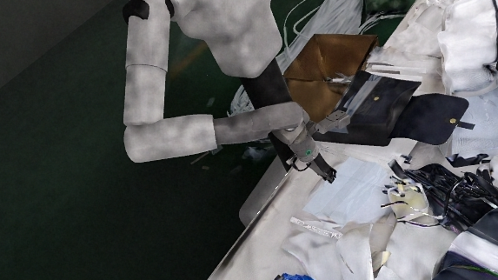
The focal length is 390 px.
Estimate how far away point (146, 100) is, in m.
0.833
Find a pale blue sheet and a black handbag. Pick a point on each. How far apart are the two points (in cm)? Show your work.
Pale blue sheet: at (350, 185), depth ≈ 102.8 cm
Black handbag: at (383, 112), depth ≈ 106.4 cm
Gap across the image ≈ 21.9 cm
Depth gap = 106.4 - 102.8 = 3.6 cm
Total distance = sqrt(gap across the image^2 + depth gap^2) = sqrt(21.9^2 + 3.6^2) = 22.2 cm
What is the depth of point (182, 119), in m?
0.838
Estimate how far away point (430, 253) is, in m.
0.859
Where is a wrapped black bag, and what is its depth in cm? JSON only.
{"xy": [487, 259], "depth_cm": 74.1}
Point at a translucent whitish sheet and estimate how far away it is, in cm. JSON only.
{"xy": [311, 254], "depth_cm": 97.7}
